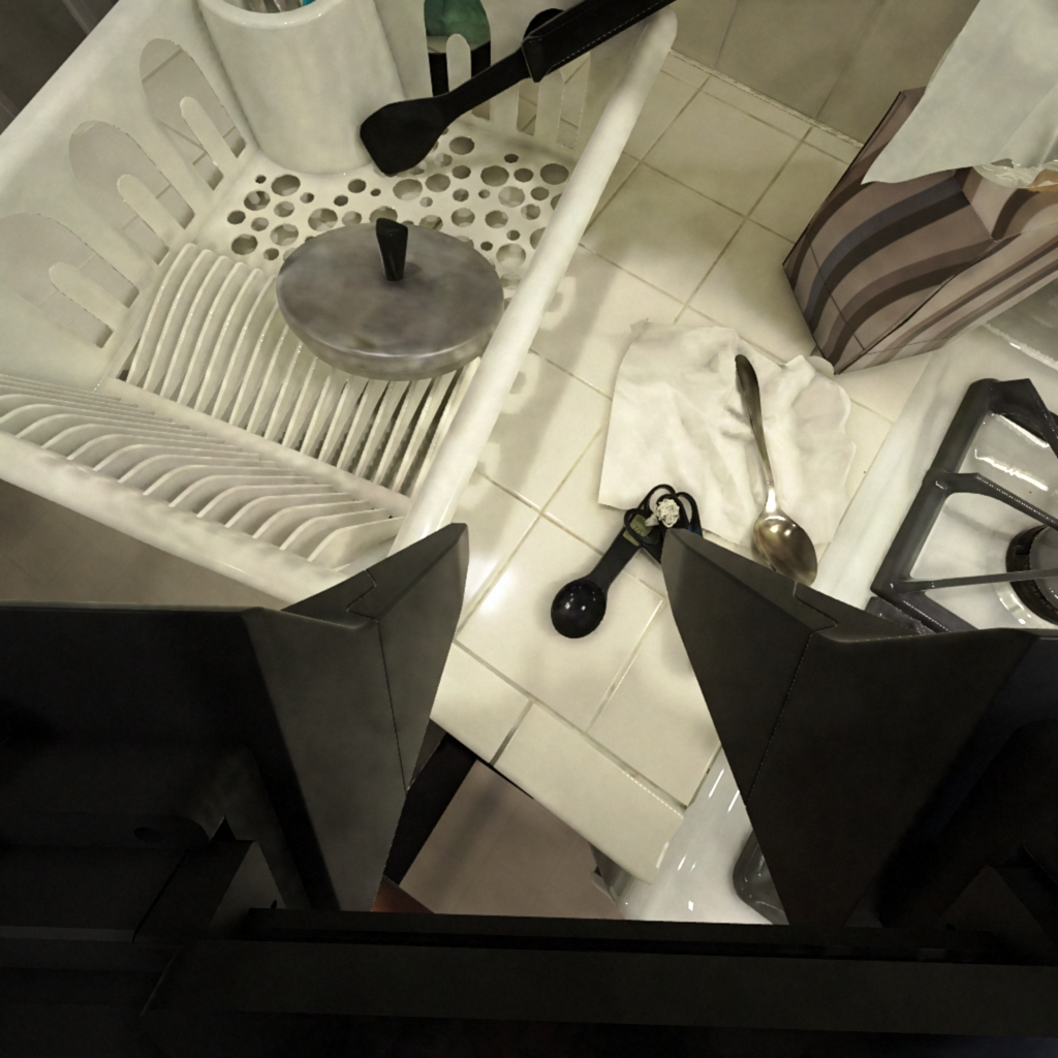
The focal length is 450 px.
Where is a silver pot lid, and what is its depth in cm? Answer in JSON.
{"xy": [361, 282], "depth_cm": 30.3}
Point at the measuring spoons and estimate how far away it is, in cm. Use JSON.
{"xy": [577, 613], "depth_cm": 31.8}
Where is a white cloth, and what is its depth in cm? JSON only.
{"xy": [661, 421], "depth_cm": 34.6}
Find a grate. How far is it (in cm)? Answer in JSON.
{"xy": [957, 440], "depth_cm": 36.2}
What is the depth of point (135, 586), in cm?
122.0
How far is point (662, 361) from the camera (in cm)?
36.0
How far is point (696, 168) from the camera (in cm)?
41.3
